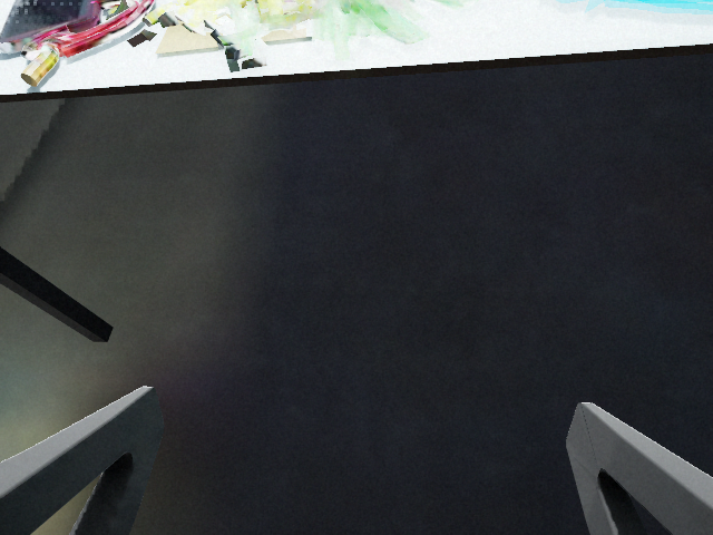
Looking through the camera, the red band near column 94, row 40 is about 36cm away.
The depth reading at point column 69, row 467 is 8cm.
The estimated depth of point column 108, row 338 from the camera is 109cm.
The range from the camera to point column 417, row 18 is 32cm.
